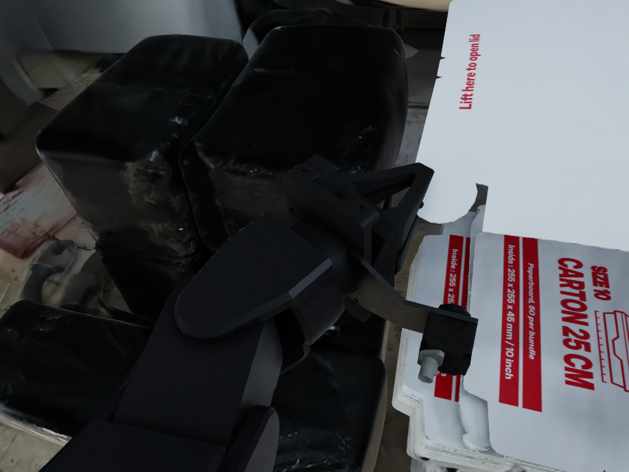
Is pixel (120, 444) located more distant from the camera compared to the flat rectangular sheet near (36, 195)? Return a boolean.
False
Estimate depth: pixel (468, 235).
73 cm
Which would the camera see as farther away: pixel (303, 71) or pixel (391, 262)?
Pixel (303, 71)
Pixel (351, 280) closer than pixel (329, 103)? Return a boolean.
True
